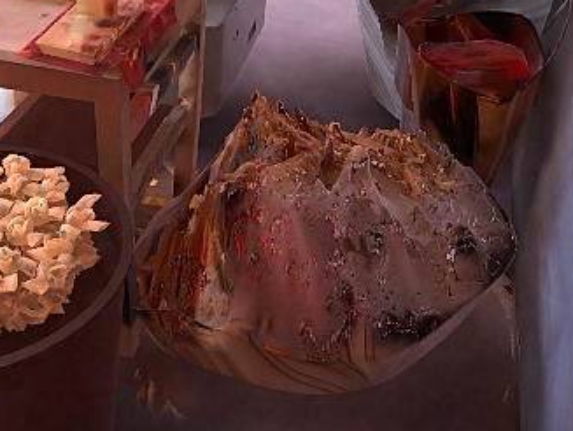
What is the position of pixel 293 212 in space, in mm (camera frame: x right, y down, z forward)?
(8, -3, 1019)

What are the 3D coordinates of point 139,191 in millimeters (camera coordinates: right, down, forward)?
(-194, -31, 1020)

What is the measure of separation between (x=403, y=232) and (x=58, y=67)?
49.9 cm

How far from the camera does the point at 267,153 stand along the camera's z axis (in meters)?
1.109

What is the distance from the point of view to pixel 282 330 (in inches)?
39.70

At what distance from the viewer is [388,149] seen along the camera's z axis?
1228 mm

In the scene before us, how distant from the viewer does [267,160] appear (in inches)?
43.24

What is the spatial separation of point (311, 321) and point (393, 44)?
70.9cm

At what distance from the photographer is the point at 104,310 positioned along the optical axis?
0.717 metres

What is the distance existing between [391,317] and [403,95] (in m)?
0.484

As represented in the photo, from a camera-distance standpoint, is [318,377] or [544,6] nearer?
[318,377]

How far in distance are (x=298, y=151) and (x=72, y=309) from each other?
44.7 centimetres

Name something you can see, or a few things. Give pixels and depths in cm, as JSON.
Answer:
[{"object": "brown bag", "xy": [502, 114], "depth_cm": 130.1}, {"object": "lumpy bag", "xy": [323, 298], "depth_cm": 100.7}]

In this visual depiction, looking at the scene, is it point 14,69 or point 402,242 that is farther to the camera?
point 402,242

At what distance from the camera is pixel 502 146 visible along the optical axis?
1389mm

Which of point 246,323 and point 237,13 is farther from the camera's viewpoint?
point 237,13

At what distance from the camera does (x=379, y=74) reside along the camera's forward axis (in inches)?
65.00

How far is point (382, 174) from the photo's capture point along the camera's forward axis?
1137mm
